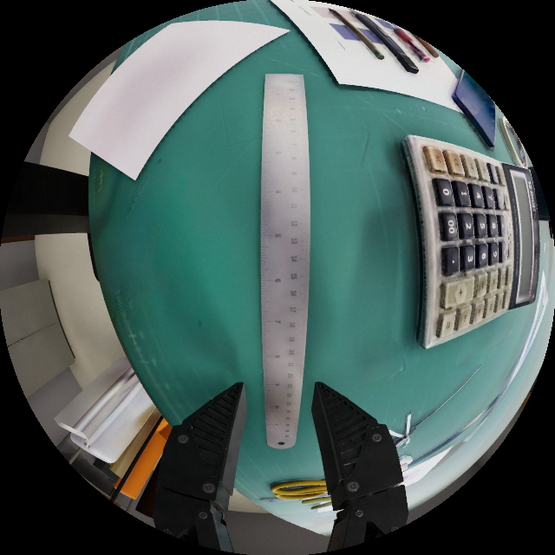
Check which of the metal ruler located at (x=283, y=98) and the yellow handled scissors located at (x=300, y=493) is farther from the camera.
The yellow handled scissors

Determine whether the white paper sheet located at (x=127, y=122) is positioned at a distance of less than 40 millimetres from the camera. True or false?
False

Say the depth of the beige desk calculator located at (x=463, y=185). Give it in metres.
0.079 metres

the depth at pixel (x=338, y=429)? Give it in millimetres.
66 millimetres

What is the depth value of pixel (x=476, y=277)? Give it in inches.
3.6 inches

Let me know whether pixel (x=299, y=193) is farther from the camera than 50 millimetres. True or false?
True

